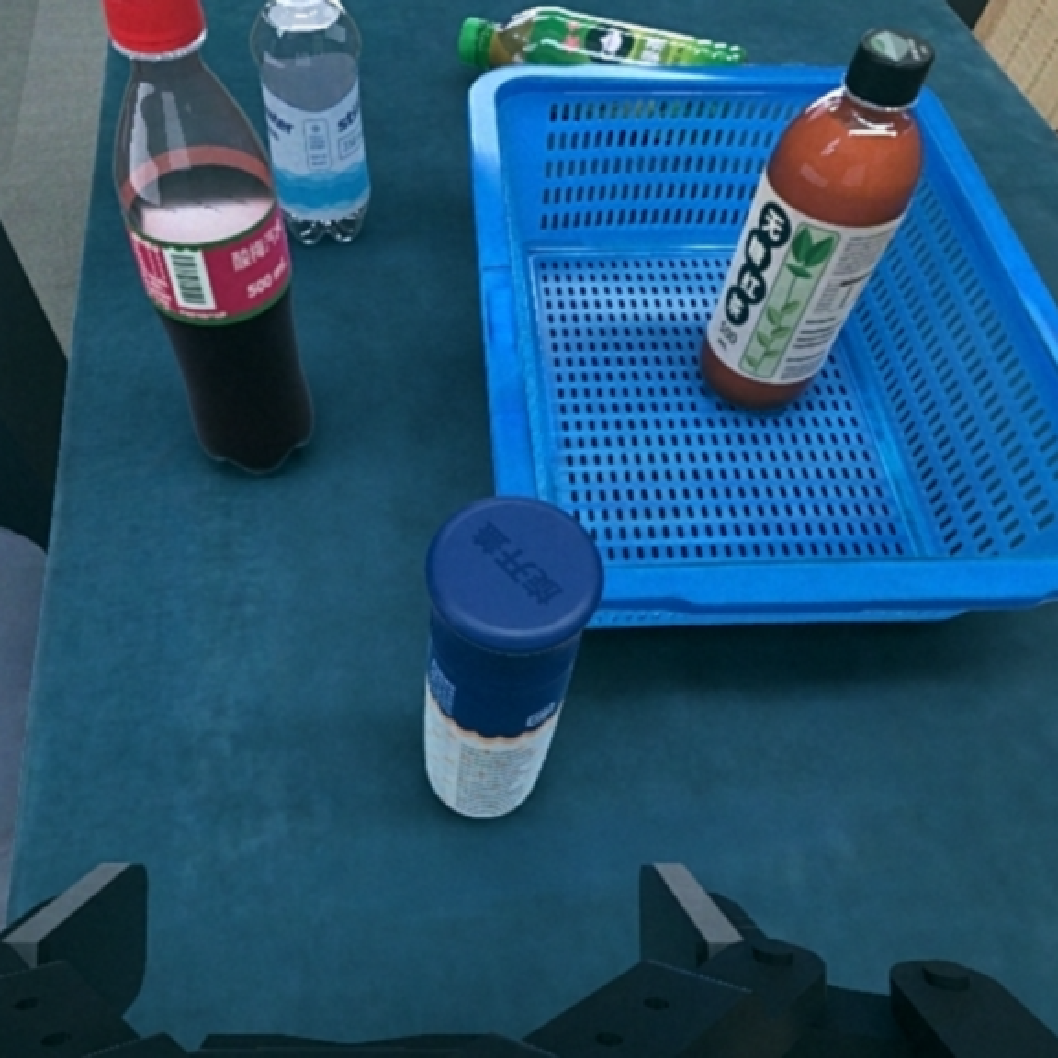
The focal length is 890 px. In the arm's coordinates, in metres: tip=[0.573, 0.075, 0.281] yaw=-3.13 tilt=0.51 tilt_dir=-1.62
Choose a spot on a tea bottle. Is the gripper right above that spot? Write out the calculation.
Tea bottle: pixel (820, 206)
Spot straight below the gripper: (410, 1010)
Gap right in the image ≈ 0.172 m
Gap up in the image ≈ 0.300 m
Image right, in the arm's axes = (cos(yaw), sin(yaw)) = (cos(-3.13), sin(-3.13)) = (-1.000, -0.012)
Image up, in the arm's axes = (-sin(yaw), cos(yaw)) = (0.012, -1.000)
Move = gap right * image right + gap up * image up = 0.172 * (-1.000, -0.012) + 0.300 * (0.012, -1.000) = (-0.168, -0.302) m
Goal = tip + move = (0.573, 0.075) + (-0.168, -0.302) = (0.405, -0.227) m
Length of the move = sqrt((-0.168)^2 + (-0.302)^2) = 0.346 m
Lined up (within 0.02 m)? 0.346 >= 0.02, so no
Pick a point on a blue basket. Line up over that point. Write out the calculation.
Blue basket: pixel (522, 390)
Spot straight below the gripper: (410, 1010)
Gap right in the image ≈ 0.043 m
Gap up in the image ≈ 0.225 m
Image right, in the arm's axes = (cos(yaw), sin(yaw)) = (cos(-3.13), sin(-3.13)) = (-1.000, -0.012)
Image up, in the arm's axes = (-sin(yaw), cos(yaw)) = (0.012, -1.000)
Move = gap right * image right + gap up * image up = 0.043 * (-1.000, -0.012) + 0.225 * (0.012, -1.000) = (-0.040, -0.226) m
Goal = tip + move = (0.573, 0.075) + (-0.040, -0.226) = (0.533, -0.151) m
Length of the move = sqrt((-0.040)^2 + (-0.226)^2) = 0.230 m
Already lined up (within 0.02 m)? 0.230 >= 0.02, so no
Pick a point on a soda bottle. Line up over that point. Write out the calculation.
Soda bottle: pixel (247, 351)
Spot straight below the gripper: (410, 1010)
Gap right in the image ≈ -0.079 m
Gap up in the image ≈ 0.252 m
Image right, in the arm's axes = (cos(yaw), sin(yaw)) = (cos(-3.13), sin(-3.13)) = (-1.000, -0.012)
Image up, in the arm's axes = (-sin(yaw), cos(yaw)) = (0.012, -1.000)
Move = gap right * image right + gap up * image up = -0.079 * (-1.000, -0.012) + 0.252 * (0.012, -1.000) = (0.082, -0.251) m
Goal = tip + move = (0.573, 0.075) + (0.082, -0.251) = (0.655, -0.176) m
Length of the move = sqrt(0.082^2 + (-0.251)^2) = 0.264 m
Already lined up (within 0.02 m)? 0.264 >= 0.02, so no
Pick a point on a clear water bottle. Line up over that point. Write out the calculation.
Clear water bottle: pixel (324, 65)
Spot straight below the gripper: (410, 1010)
Gap right in the image ≈ -0.056 m
Gap up in the image ≈ 0.435 m
Image right, in the arm's axes = (cos(yaw), sin(yaw)) = (cos(-3.13), sin(-3.13)) = (-1.000, -0.012)
Image up, in the arm's axes = (-sin(yaw), cos(yaw)) = (0.012, -1.000)
Move = gap right * image right + gap up * image up = -0.056 * (-1.000, -0.012) + 0.435 * (0.012, -1.000) = (0.061, -0.434) m
Goal = tip + move = (0.573, 0.075) + (0.061, -0.434) = (0.634, -0.359) m
Length of the move = sqrt(0.061^2 + (-0.434)^2) = 0.438 m
Already lined up (within 0.02 m)? 0.438 >= 0.02, so no
